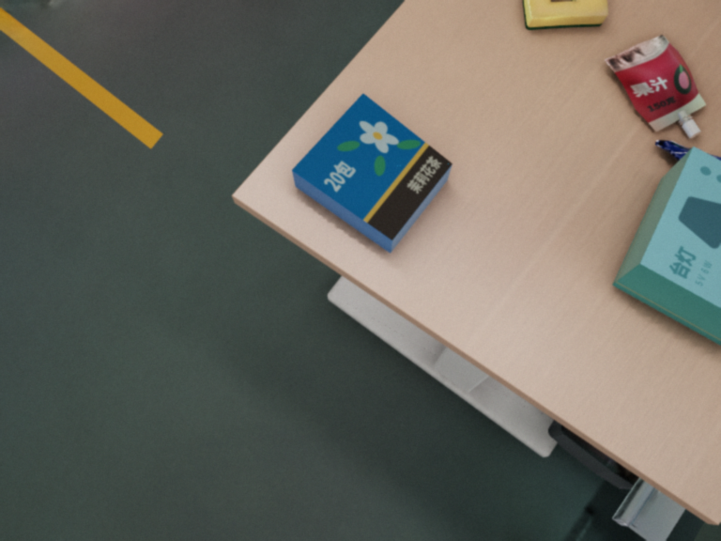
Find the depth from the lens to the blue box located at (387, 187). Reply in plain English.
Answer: Estimated at 862 mm.
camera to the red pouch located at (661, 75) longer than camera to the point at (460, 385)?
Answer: No
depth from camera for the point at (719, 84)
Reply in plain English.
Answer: Roughly 956 mm from the viewpoint.
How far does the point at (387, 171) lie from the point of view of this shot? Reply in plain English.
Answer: That's 867 mm.
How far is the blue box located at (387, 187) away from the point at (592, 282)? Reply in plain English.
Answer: They're about 263 mm apart.
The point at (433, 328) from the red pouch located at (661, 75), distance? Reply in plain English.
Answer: Around 416 mm.
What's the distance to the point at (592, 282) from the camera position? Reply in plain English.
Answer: Roughly 887 mm.
